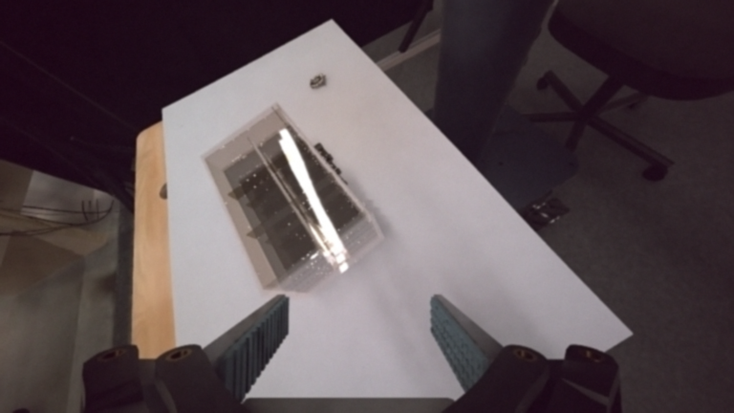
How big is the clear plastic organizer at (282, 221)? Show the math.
Real size ≈ 24.4 cm
Edge pixels: (230, 133), (334, 279)
Apparent size = sqrt((334 - 230)^2 + (279 - 133)^2) = 179 px
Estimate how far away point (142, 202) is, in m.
0.465
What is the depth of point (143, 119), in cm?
121.0
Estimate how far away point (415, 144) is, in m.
0.362
